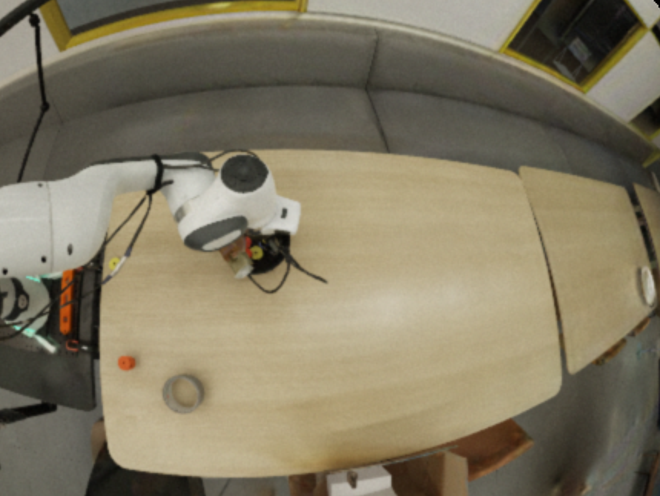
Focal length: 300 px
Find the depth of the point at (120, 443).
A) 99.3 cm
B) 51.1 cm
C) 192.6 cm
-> B
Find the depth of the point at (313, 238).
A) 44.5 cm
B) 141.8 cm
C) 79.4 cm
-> C
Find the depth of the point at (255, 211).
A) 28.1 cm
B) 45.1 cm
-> B
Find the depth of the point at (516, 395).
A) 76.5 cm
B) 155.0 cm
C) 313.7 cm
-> A
